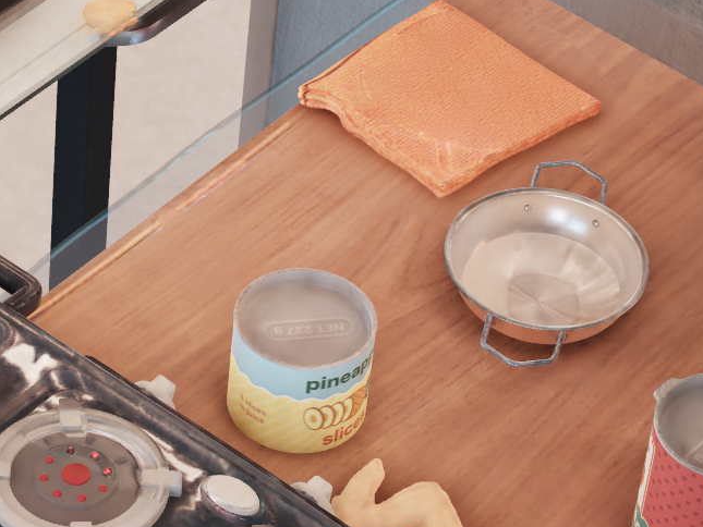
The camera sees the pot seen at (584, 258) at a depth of 5.8 feet.
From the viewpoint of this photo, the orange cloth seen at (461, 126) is 6.0 feet away.
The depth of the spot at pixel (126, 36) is 6.2 feet.
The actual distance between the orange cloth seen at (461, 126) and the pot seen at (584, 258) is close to 0.4 feet.
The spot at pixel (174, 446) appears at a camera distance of 5.3 feet.
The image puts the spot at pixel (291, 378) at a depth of 5.4 feet.
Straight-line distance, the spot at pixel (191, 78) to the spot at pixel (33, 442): 4.3 feet.
